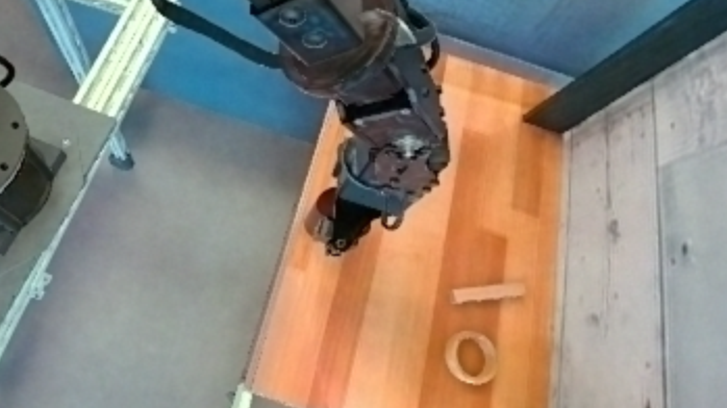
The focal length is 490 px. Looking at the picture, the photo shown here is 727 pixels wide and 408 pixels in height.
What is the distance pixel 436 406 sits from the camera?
455mm

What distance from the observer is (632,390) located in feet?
1.331

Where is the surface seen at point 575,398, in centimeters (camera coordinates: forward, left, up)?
(45.5, -15.4, -14.7)

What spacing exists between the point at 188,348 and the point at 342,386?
56.3 centimetres

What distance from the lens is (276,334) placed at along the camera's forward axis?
1.408 feet

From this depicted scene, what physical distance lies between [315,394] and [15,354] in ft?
2.287

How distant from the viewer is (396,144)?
24.1 centimetres

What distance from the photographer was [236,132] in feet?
3.387

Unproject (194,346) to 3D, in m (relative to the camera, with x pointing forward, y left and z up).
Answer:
(0.895, 0.331, -0.257)

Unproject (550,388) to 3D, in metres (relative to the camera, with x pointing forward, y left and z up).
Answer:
(0.487, -0.146, -0.151)

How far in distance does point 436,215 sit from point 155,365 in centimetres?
64.3

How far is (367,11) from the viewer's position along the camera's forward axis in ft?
0.551

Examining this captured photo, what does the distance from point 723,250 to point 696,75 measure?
14.2cm

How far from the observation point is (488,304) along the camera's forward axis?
495 mm

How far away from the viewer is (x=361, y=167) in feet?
0.947

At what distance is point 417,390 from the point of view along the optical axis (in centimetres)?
45.4
